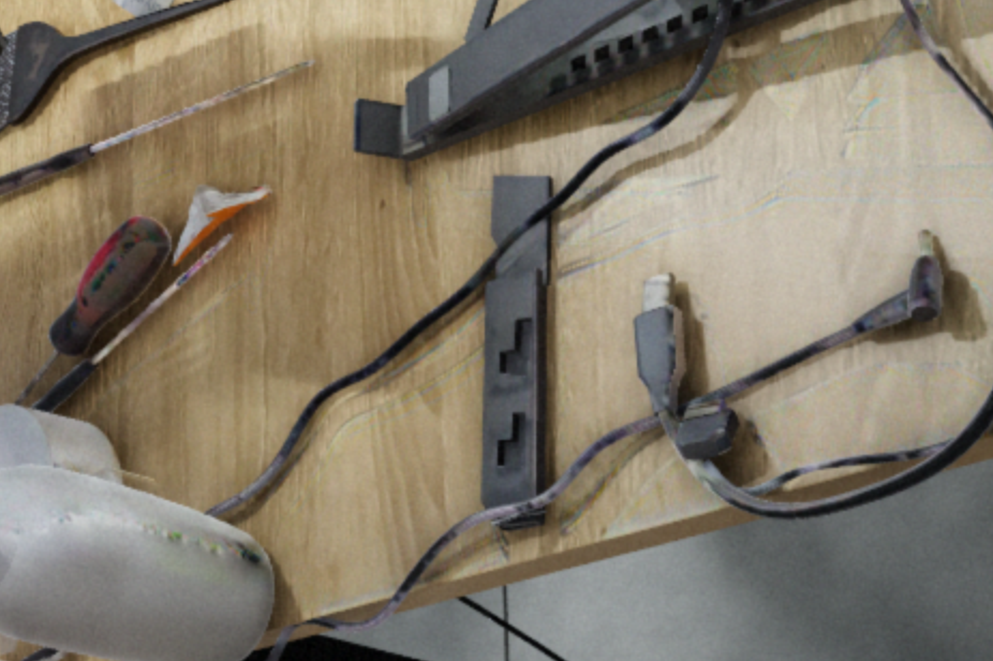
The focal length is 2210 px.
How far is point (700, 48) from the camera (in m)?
0.792
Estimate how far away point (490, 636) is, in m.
1.816
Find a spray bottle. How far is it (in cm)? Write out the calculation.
Location: (194, 576)
Edges: (91, 656), (133, 489)
Size in the image = sqrt((133 - 91)^2 + (656 - 489)^2) = 172 px
Physical size: about 6.7 cm
Depth = focal length * physical size / size in the image = 2210 * 6.7 / 172 = 86.1 cm
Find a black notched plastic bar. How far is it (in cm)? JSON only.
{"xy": [511, 464], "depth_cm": 81.2}
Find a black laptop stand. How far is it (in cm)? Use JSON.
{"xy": [590, 26], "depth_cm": 77.0}
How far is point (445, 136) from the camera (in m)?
0.870
